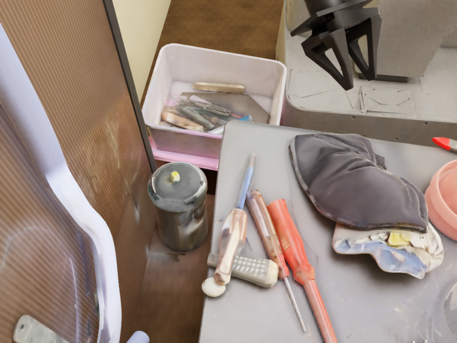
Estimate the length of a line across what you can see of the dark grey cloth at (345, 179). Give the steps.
Real size ≈ 14.6 cm
Edges: (297, 176), (414, 185)
Size in pixels = √((414 - 297)² + (185 - 176)²) = 117 px
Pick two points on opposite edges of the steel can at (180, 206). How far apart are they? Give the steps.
Real size ≈ 11.6 cm
Edges: (154, 207), (206, 206)
Size in pixels = √((206 - 154)² + (207 - 206)²) = 52 px
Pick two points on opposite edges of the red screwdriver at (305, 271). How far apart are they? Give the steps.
Real size ≈ 2.6 cm
Edges: (293, 276), (314, 268)
Size in pixels = √((314 - 293)² + (276 - 268)²) = 22 px
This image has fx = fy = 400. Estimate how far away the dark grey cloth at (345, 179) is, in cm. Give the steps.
Depth = focal length × real size / size in pixels = 400 × 14.6 / 117 = 49.9 cm
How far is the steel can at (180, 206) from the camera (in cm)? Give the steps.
Depth = focal length × real size / size in pixels = 400 × 11.6 / 52 = 89.2 cm
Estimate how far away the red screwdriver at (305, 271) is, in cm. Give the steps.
Depth = focal length × real size / size in pixels = 400 × 2.6 / 22 = 47.3 cm
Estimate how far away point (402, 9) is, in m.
0.837
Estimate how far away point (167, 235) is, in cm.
93.7
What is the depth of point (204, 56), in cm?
102.5
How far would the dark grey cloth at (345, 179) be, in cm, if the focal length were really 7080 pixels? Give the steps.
Depth = focal length × real size / size in pixels = 7080 × 14.6 / 117 = 883.5 cm
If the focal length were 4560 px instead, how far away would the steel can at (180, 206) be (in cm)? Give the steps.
Depth = focal length × real size / size in pixels = 4560 × 11.6 / 52 = 1017.2 cm
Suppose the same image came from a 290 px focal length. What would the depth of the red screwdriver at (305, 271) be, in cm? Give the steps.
Depth = focal length × real size / size in pixels = 290 × 2.6 / 22 = 34.3 cm
